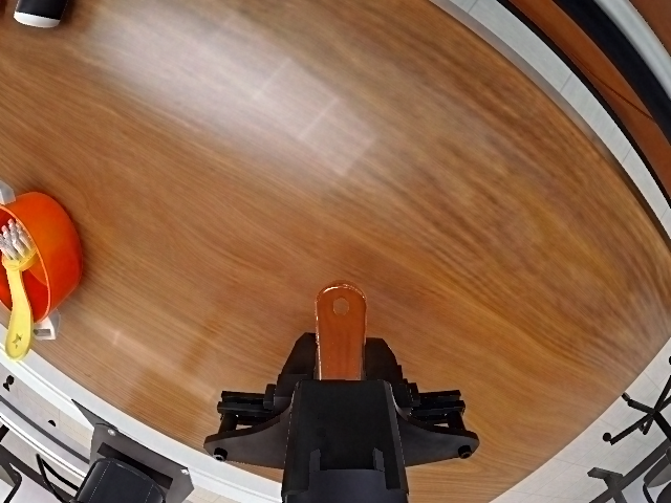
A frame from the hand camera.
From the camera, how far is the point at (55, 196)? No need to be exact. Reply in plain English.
Along the camera's viewing axis, the point at (55, 196) is 7 in out.
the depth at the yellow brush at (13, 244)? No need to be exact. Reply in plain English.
The camera is separated from the yellow brush at (13, 244) by 6 in.
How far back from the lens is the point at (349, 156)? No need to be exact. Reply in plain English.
Along the camera's viewing axis, the point at (349, 156) is 7 in out.
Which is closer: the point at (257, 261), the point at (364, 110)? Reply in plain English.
In this photo, of the point at (257, 261) and the point at (364, 110), the one closer to the camera is the point at (364, 110).
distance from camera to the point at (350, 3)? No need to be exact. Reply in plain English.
The distance between the lens and the point at (350, 3) is 6 in.
